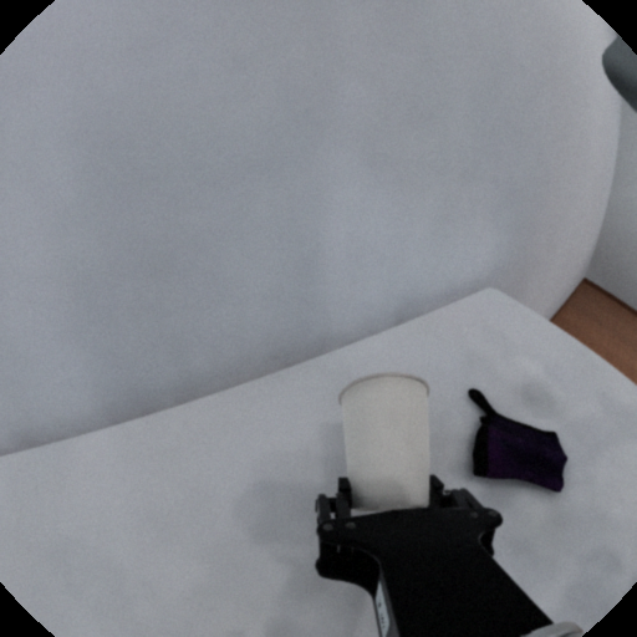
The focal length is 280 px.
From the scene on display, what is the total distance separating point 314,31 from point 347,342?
0.404 metres

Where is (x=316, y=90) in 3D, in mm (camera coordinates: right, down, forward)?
(-2, -219, 212)

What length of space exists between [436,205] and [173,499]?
0.490 m

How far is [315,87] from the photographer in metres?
0.210

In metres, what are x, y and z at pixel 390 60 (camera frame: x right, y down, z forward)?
(0.081, -0.292, 0.221)

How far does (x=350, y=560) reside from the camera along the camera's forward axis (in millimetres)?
94

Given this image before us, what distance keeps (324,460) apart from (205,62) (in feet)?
1.224

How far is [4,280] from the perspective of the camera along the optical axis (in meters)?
0.138

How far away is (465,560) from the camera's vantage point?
2.59 inches

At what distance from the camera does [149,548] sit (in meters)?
0.156

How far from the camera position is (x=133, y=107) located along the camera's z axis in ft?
0.475

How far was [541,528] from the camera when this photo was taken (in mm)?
164

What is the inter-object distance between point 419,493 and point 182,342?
0.260 m

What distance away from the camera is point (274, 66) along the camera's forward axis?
18.1 cm

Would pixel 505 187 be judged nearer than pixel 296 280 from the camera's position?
No

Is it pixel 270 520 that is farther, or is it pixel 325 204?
pixel 325 204

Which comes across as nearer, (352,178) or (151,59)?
(151,59)
